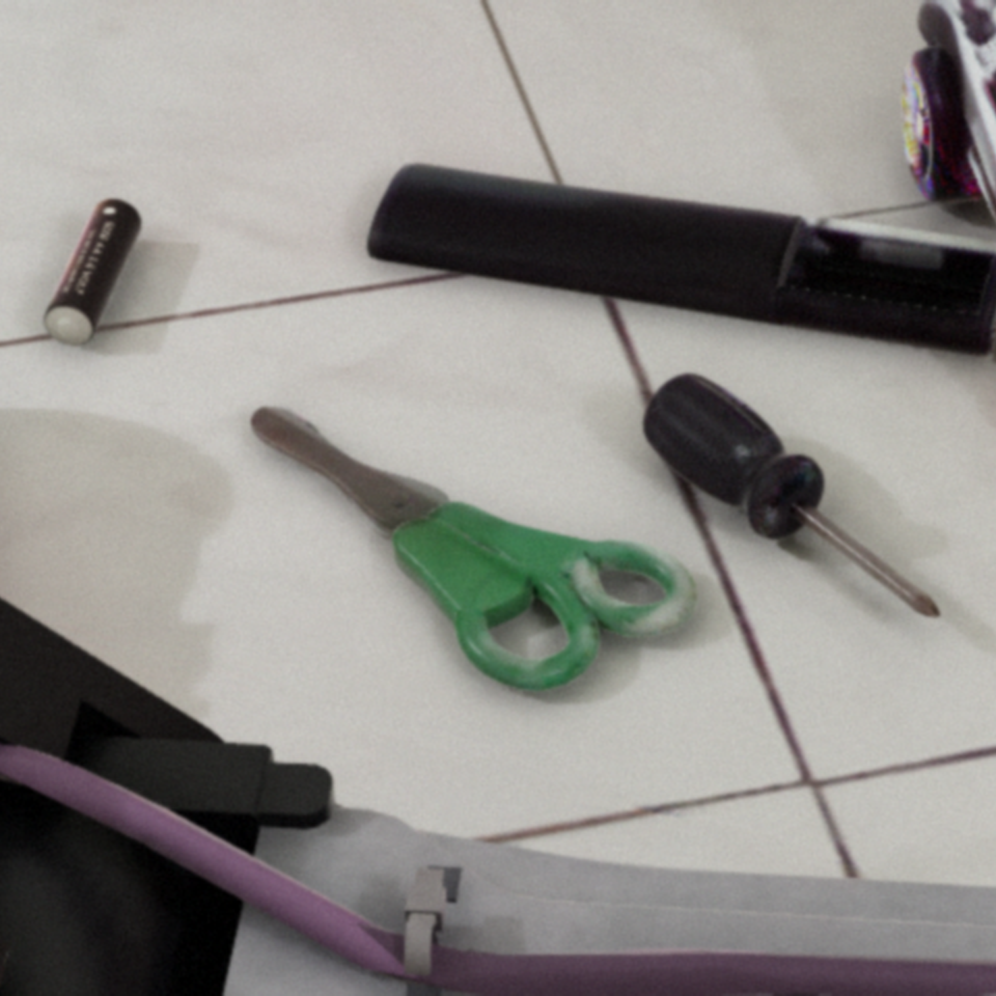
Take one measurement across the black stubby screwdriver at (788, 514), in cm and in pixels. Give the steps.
Actual size ≈ 2.1 cm
Endpoints: (770, 539), (821, 471)
Size in the image = √((821 - 770)² + (539 - 471)²) = 85 px
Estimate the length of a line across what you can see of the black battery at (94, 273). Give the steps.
Actual size ≈ 1.4 cm
Endpoints: (68, 261), (117, 283)
Size in the image = √((117 - 68)² + (283 - 261)²) = 54 px
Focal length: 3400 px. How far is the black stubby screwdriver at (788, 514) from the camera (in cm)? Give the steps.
Depth = focal length · actual size / size in the image = 3400 · 2.1 / 85 = 84.0 cm
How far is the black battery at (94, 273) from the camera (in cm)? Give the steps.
Depth = focal length · actual size / size in the image = 3400 · 1.4 / 54 = 88.1 cm
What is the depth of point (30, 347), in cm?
89.9
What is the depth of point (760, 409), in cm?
87.1
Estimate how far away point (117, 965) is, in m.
0.508
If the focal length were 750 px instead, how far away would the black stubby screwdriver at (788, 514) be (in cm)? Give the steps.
Depth = focal length · actual size / size in the image = 750 · 2.1 / 85 = 18.5 cm
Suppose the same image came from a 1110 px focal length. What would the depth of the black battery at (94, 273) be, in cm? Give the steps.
Depth = focal length · actual size / size in the image = 1110 · 1.4 / 54 = 28.8 cm
